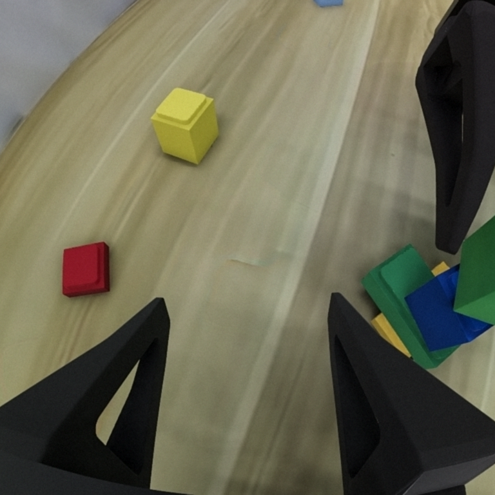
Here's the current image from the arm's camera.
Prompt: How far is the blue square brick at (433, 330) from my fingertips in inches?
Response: About 3.6 inches.

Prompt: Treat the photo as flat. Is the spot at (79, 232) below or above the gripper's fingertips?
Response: Above.

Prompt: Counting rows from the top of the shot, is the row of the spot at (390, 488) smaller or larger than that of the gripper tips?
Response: Larger.

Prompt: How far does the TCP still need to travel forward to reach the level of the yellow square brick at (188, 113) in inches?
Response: About 5.1 inches.

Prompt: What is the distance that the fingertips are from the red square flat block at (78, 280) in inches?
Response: About 5.1 inches.

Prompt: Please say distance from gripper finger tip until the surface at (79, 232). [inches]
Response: About 6.4 inches.

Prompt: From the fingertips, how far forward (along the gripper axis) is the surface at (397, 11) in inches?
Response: About 14.4 inches.

